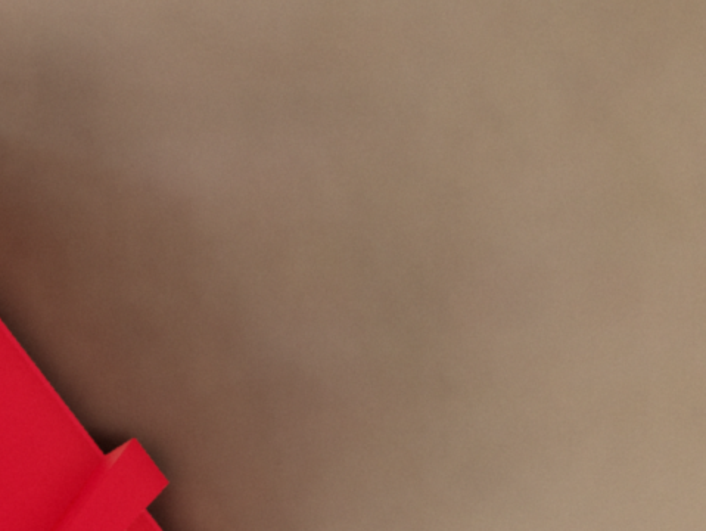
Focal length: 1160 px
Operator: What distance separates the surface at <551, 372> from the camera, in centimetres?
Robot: ~26.9cm
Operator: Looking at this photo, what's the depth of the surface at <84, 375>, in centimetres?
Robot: ~28.6cm
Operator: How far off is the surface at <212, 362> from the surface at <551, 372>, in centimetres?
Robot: ~8.0cm
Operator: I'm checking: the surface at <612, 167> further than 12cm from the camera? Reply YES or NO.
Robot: YES
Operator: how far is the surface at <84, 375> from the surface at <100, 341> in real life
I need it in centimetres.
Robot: ~1.0cm
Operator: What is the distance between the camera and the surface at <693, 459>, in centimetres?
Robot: ~26.9cm
